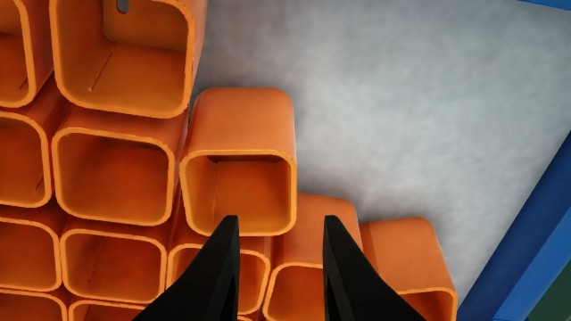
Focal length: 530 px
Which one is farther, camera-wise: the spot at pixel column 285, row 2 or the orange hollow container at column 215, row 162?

The orange hollow container at column 215, row 162

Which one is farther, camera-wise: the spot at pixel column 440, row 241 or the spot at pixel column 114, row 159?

The spot at pixel column 440, row 241

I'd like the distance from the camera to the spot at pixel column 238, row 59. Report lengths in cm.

Around 16.1 cm

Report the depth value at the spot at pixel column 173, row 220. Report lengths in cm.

Around 17.4 cm

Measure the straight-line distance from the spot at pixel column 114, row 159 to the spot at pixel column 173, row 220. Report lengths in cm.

Around 2.8 cm

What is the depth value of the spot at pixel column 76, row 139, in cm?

Around 15.3 cm

